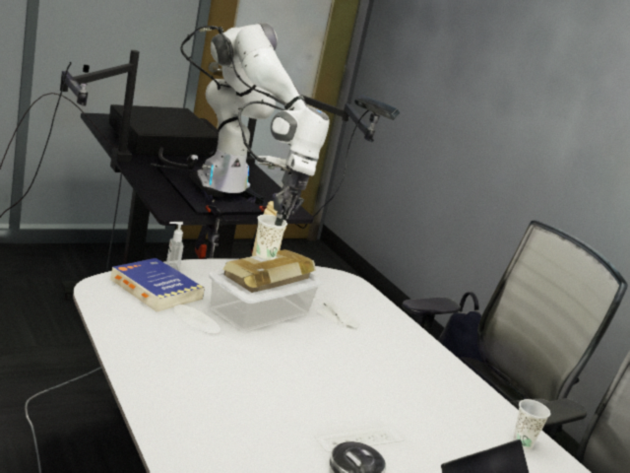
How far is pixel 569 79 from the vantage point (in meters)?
3.71

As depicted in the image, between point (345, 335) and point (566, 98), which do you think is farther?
point (566, 98)

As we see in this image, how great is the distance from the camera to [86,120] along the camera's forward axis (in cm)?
383.3

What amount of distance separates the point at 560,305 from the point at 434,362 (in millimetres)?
582

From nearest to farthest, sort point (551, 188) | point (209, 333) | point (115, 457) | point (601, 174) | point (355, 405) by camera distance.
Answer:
1. point (355, 405)
2. point (209, 333)
3. point (115, 457)
4. point (601, 174)
5. point (551, 188)

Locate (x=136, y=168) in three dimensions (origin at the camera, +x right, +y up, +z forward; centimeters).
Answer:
(-69.0, 26.0, 339.5)

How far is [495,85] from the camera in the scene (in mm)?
4106

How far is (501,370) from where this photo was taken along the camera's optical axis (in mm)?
3283

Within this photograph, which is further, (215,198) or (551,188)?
(551,188)

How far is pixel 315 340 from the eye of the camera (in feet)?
8.88

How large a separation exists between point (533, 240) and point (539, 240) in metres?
0.03

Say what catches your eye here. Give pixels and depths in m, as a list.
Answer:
- plastic storage box [220, 303]: 2.711 m
- blue book [163, 279]: 2.779 m
- brown cardboard box [249, 272]: 2.644 m
- paper cup [272, 239]: 2.574 m

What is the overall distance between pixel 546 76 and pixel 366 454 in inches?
88.97

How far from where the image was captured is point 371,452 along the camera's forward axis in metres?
2.16

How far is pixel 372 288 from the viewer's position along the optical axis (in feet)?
10.36

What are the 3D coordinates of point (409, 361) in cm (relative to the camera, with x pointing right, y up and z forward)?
(29.3, -38.4, 271.0)

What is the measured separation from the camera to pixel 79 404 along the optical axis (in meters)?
3.40

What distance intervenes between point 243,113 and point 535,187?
1.48m
